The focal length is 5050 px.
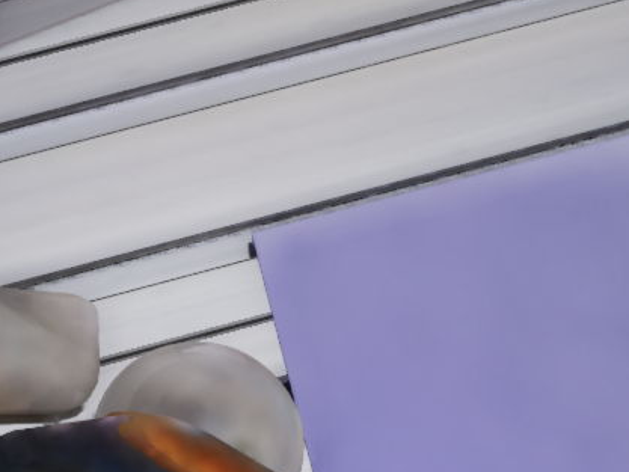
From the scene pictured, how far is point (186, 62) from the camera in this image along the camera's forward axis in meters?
1.396

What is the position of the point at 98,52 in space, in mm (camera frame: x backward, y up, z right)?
(-1395, 51, -60)

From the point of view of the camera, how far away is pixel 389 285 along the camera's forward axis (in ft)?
4.537

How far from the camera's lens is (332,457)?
4.494ft

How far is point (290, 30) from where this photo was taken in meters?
1.401

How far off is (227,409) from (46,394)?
0.056 metres

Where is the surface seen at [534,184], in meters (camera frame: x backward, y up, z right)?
(-1.393, 0.014, 0.061)

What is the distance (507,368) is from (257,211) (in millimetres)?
81

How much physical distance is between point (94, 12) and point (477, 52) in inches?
4.21

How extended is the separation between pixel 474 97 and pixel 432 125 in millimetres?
15

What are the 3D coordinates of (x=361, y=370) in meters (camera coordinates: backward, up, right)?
(-1.376, -0.037, 0.013)

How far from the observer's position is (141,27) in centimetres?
140.0

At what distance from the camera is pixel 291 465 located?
1.330 m

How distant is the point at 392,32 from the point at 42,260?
12.1cm

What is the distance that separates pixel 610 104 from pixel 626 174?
0.021m

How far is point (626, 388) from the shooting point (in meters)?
1.381

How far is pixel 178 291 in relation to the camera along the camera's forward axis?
4.528ft

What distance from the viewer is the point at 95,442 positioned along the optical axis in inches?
50.03
